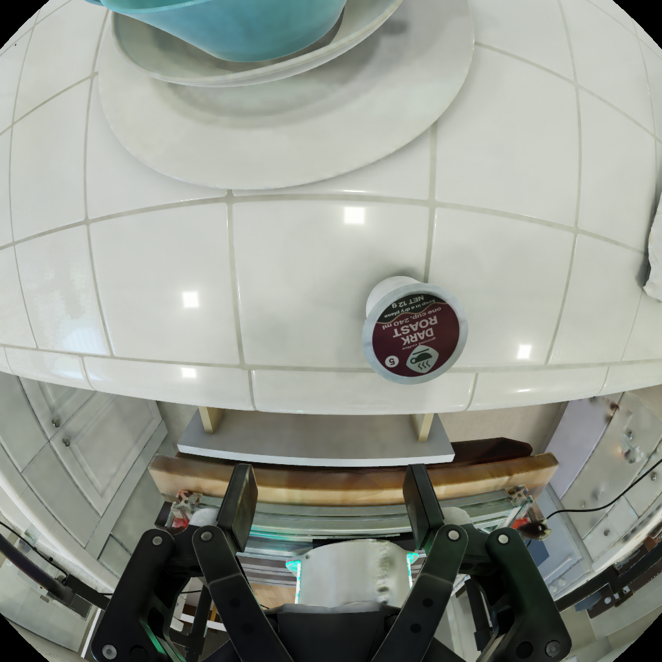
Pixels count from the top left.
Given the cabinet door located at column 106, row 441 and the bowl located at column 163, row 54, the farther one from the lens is the cabinet door.
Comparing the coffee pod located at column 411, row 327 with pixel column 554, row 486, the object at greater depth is pixel column 554, row 486.
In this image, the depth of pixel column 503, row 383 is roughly 19.3 cm.
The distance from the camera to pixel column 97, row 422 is 79.6 cm.
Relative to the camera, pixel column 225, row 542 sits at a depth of 8.0 cm.
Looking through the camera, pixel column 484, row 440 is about 40.2 cm away.
